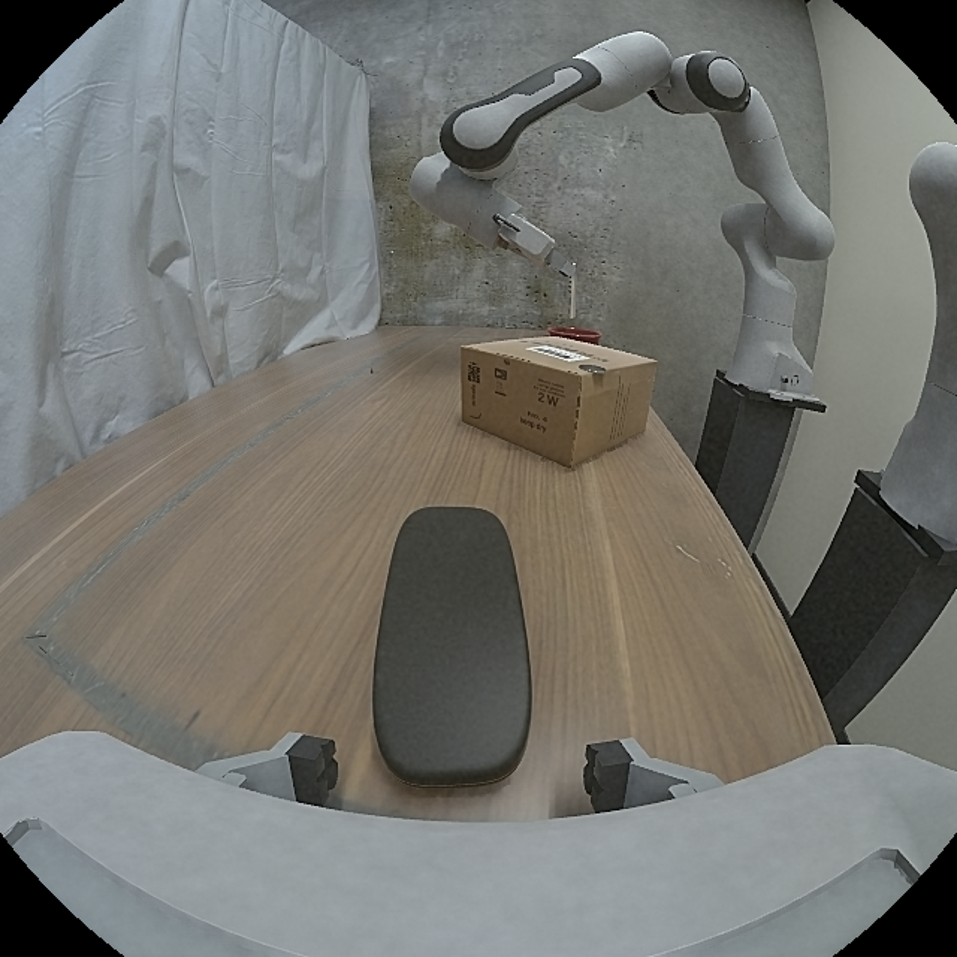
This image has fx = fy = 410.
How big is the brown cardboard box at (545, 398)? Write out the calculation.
True size ≈ 20.9 cm
Edges: (460, 381), (647, 419)
Size in the image = √((647 - 460)² + (419 - 381)²) = 191 px
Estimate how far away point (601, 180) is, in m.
0.95
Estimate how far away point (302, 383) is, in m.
0.62
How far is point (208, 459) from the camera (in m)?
0.36
